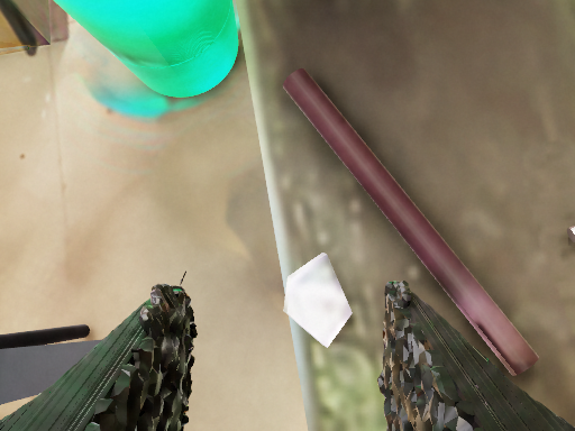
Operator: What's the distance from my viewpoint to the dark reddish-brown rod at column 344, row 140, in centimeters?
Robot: 14.8
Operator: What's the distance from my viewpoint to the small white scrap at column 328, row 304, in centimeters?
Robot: 14.7
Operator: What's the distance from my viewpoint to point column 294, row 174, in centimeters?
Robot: 15.6
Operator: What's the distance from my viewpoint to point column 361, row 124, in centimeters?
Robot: 15.7
